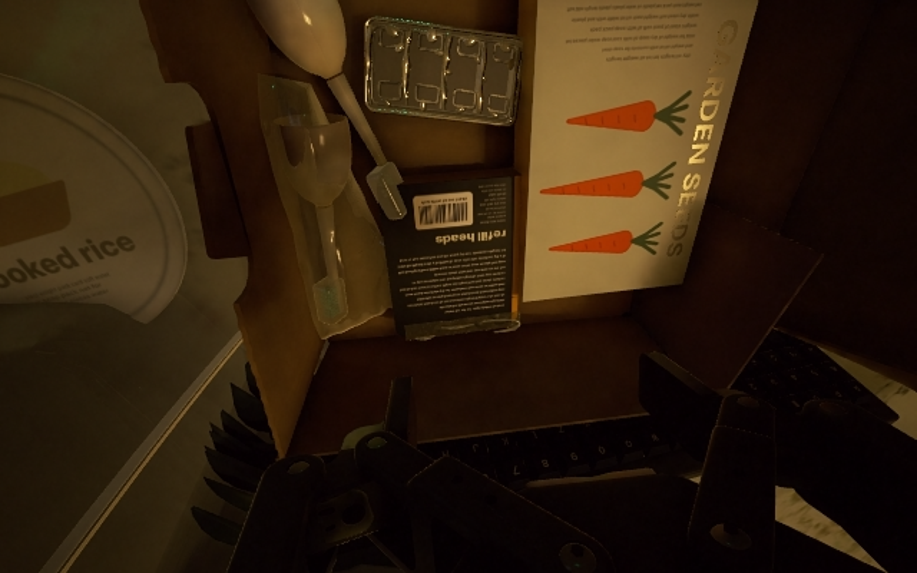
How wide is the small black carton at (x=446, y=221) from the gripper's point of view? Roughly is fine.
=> 8 cm
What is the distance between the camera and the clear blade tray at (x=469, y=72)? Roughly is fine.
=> 21 cm
